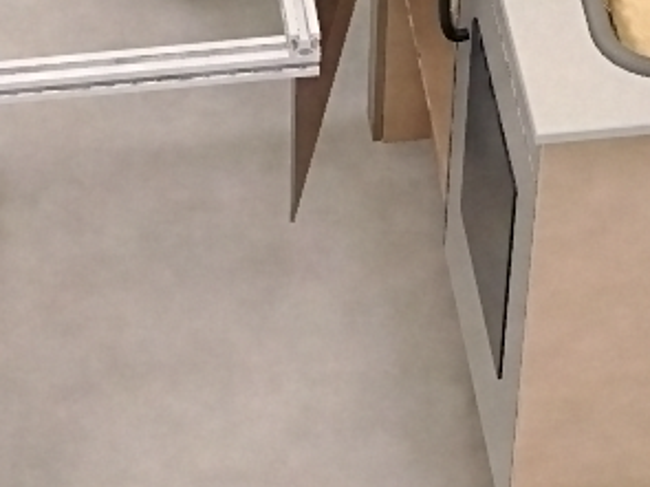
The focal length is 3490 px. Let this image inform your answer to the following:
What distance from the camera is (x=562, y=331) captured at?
7.446 ft

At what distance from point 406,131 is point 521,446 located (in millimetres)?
695

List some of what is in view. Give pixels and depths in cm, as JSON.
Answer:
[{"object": "door", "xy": [474, 195], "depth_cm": 242.4}]

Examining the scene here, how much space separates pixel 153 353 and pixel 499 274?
1.900 ft

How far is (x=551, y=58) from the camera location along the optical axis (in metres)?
2.146

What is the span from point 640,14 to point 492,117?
151 millimetres

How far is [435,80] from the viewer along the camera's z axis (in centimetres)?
271.0

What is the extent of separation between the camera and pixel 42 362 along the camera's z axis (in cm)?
285.4

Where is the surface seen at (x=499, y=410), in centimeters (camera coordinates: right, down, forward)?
(12.0, 11.6, 242.5)

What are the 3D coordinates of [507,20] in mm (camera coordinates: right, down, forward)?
(113, -138, 2168)

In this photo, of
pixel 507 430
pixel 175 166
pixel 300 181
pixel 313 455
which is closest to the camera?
pixel 507 430

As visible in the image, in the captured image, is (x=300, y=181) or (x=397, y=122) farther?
(x=397, y=122)

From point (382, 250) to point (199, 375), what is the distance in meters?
0.203

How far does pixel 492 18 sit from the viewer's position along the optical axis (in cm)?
228.5

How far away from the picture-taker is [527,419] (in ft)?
7.665

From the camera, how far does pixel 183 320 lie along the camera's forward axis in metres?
2.885

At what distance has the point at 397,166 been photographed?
3000 millimetres

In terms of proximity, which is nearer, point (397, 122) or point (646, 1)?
point (646, 1)
